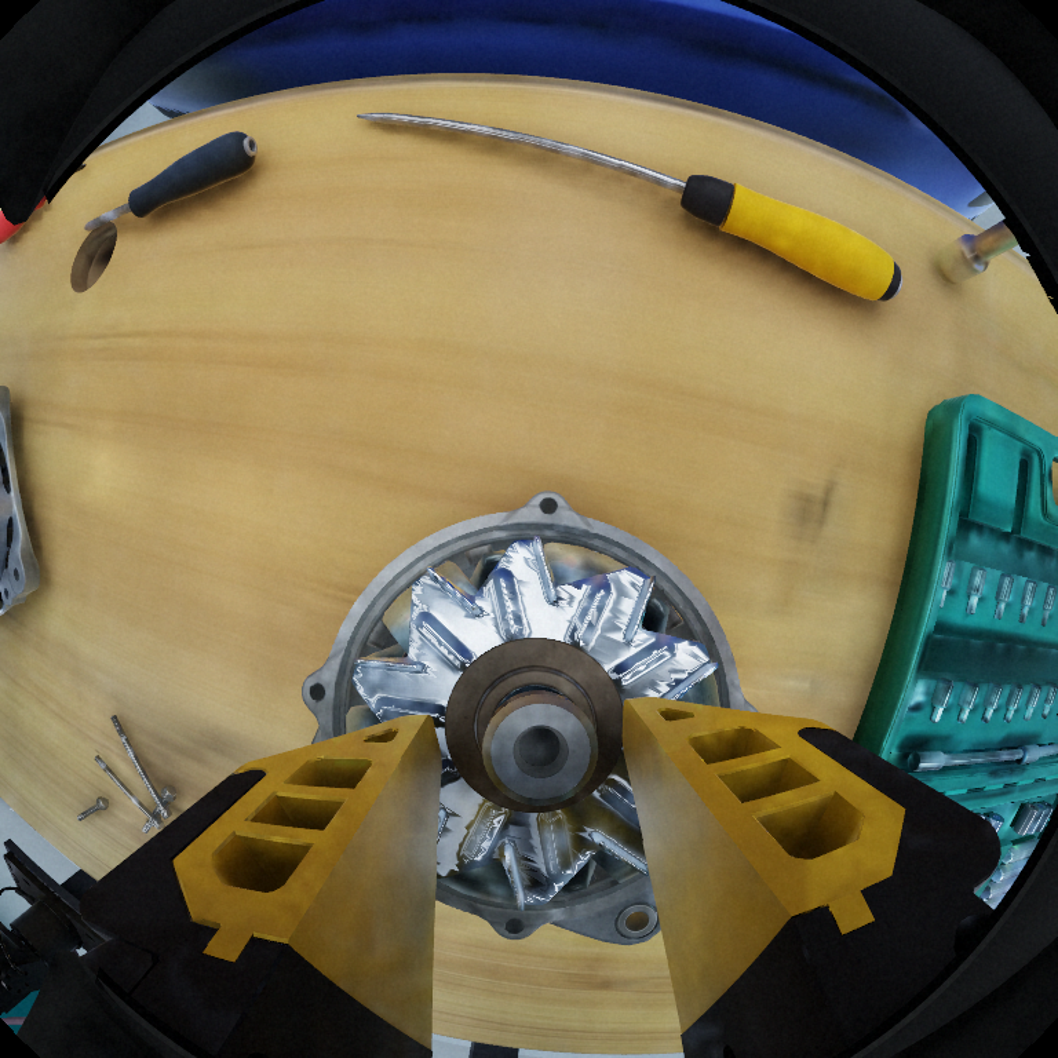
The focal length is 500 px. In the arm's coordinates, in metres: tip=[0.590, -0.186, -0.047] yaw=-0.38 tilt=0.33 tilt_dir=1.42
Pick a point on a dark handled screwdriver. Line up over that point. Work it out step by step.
Dark handled screwdriver: at (230, 161)
Going straight down, the gripper lands at: (530, 705)
Error right in the image ≈ -0.137 m
Error up in the image ≈ 0.232 m
Image right, in the arm's axes = (cos(yaw), sin(yaw)) = (cos(-0.38), sin(-0.38)) = (0.929, -0.371)
Image up, in the arm's axes = (-sin(yaw), cos(yaw)) = (0.371, 0.929)
Move = error right × image right + error up × image up = -0.137 × (0.929, -0.371) + 0.232 × (0.371, 0.929) = (-0.041, 0.266) m
New position = tip + move = (0.590, -0.186) + (-0.041, 0.266) = (0.549, 0.080) m
Distance to move = √((-0.041)² + 0.266²) = 0.269 m
Lined up before the move (within 0.02 m)? 0.269 ≥ 0.02, so no
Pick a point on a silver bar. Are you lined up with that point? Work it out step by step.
Silver bar: at (934, 756)
Going straight down, the gripper lands at: (530, 705)
Error right in the image ≈ 0.184 m
Error up in the image ≈ -0.092 m
Image right, in the arm's axes = (cos(yaw), sin(yaw)) = (cos(-0.38), sin(-0.38)) = (0.929, -0.371)
Image up, in the arm's axes = (-sin(yaw), cos(yaw)) = (0.371, 0.929)
Move = error right × image right + error up × image up = 0.184 × (0.929, -0.371) + (-0.092) × (0.371, 0.929) = (0.137, -0.154) m
New position = tip + move = (0.590, -0.186) + (0.137, -0.154) = (0.727, -0.340) m
Distance to move = √(0.137² + (-0.154)²) = 0.206 m
Lined up (within 0.02 m)? 0.206 ≥ 0.02, so no
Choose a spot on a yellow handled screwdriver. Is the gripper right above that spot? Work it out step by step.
Yellow handled screwdriver: at (820, 248)
Going straight down, the gripper lands at: (530, 705)
Error right in the image ≈ 0.128 m
Error up in the image ≈ 0.137 m
Image right, in the arm's axes = (cos(yaw), sin(yaw)) = (cos(-0.38), sin(-0.38)) = (0.929, -0.371)
Image up, in the arm's axes = (-sin(yaw), cos(yaw)) = (0.371, 0.929)
Move = error right × image right + error up × image up = 0.128 × (0.929, -0.371) + 0.137 × (0.371, 0.929) = (0.170, 0.080) m
New position = tip + move = (0.590, -0.186) + (0.170, 0.080) = (0.760, -0.106) m
Distance to move = √(0.170² + 0.080²) = 0.188 m
Lined up (within 0.02 m)? 0.188 ≥ 0.02, so no
